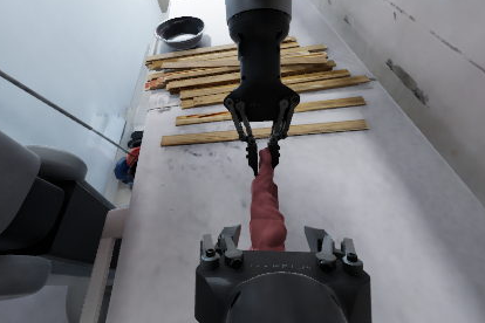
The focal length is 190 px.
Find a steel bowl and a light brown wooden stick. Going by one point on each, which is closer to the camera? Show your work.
Steel bowl: pixel (180, 36), depth ~ 76.0 cm
Light brown wooden stick: pixel (209, 63), depth ~ 59.8 cm
Comparison: 59.8 < 76.0
Closer to the camera: light brown wooden stick
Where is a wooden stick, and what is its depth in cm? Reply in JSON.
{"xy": [326, 107], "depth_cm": 51.4}
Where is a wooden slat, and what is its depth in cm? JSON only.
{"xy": [171, 84], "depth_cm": 56.5}
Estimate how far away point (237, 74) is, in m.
0.581
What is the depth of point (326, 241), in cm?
13.0
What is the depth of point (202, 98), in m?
0.542
